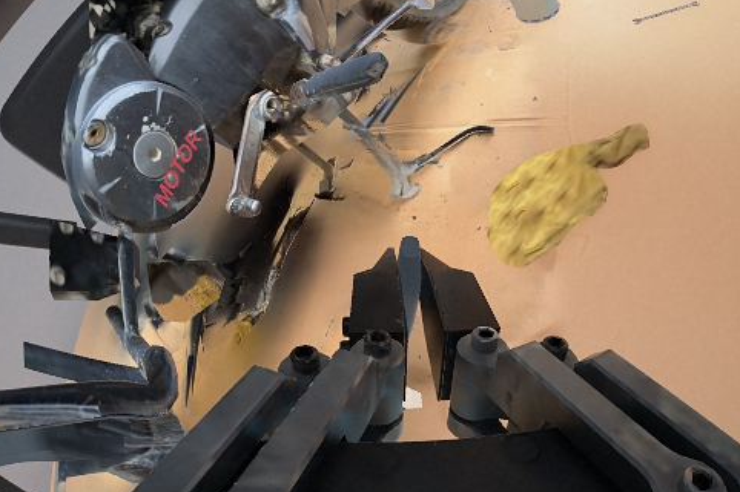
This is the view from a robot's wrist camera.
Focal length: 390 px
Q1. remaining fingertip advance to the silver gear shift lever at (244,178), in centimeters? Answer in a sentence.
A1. The approach-axis offset between the TCP and the silver gear shift lever at (244,178) is 23.7 centimeters.

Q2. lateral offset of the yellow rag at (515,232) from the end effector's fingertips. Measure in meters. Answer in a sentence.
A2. The side offset from the fingertips to the yellow rag at (515,232) works out to 0.173 meters to the right.

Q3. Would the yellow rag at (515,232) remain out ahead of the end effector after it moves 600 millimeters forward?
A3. no

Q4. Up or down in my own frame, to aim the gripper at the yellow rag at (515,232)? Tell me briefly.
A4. It's down.

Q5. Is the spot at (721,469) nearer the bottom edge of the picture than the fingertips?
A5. Yes.

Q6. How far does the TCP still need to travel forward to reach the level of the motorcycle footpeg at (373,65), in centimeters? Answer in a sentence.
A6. The forward offset of the motorcycle footpeg at (373,65) from the gripper's fingertips along the gripper's pointing direction is 22.8 centimeters.

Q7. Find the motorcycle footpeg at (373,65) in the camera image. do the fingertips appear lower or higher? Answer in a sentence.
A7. The fingertips are lower in the camera image.

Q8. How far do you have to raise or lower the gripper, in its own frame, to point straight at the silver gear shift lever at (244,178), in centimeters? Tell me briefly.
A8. Go 2.3 centimeters down.

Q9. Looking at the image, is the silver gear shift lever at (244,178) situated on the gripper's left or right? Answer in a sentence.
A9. In this image, the silver gear shift lever at (244,178) sits on the gripper's left.

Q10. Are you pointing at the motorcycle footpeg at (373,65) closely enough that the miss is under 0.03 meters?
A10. no

